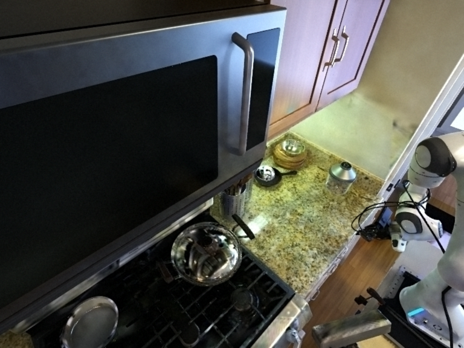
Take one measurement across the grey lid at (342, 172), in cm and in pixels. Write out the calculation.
Actual span ≈ 11.0 cm
Edge pixels: (342, 161), (342, 182)
Apparent span = 182 - 161 = 21 px
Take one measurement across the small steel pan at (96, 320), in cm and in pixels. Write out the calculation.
Actual span ≈ 17.2 cm
Edge pixels: (63, 322), (118, 322)
Apparent span = 118 - 63 = 55 px
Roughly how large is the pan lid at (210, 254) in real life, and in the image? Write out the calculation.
Actual span ≈ 27.1 cm
Edge pixels: (171, 254), (241, 254)
Apparent span = 241 - 171 = 70 px
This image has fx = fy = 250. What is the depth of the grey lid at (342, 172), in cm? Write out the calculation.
Depth = focal length * actual span / apparent span = 250 * 11.0 / 21 = 131.0 cm
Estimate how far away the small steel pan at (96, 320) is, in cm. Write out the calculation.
Depth = focal length * actual span / apparent span = 250 * 17.2 / 55 = 78.2 cm
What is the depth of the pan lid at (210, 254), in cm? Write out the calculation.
Depth = focal length * actual span / apparent span = 250 * 27.1 / 70 = 96.8 cm
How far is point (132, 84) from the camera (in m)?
0.344
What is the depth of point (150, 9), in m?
0.406
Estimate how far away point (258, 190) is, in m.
1.375
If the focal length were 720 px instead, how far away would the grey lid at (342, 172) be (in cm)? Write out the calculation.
Depth = focal length * actual span / apparent span = 720 * 11.0 / 21 = 377.1 cm
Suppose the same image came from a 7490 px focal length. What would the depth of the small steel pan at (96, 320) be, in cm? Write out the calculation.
Depth = focal length * actual span / apparent span = 7490 * 17.2 / 55 = 2342.3 cm
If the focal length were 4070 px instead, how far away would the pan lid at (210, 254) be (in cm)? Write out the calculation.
Depth = focal length * actual span / apparent span = 4070 * 27.1 / 70 = 1575.7 cm
